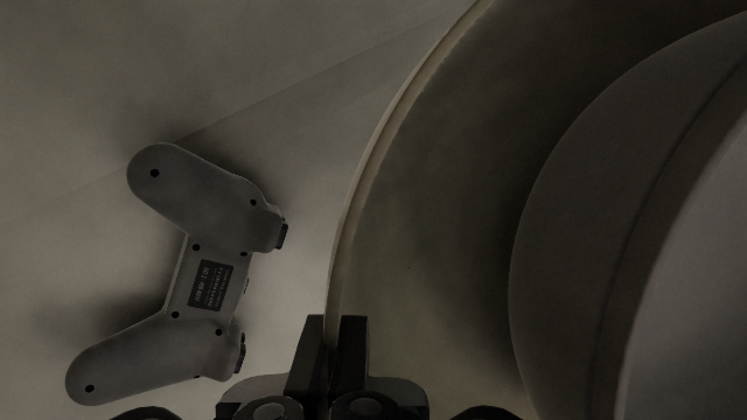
- Quick sanity check: is the grey game controller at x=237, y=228 closer than 0.1 m to the end effector tips?
(A) Yes
(B) No
- B
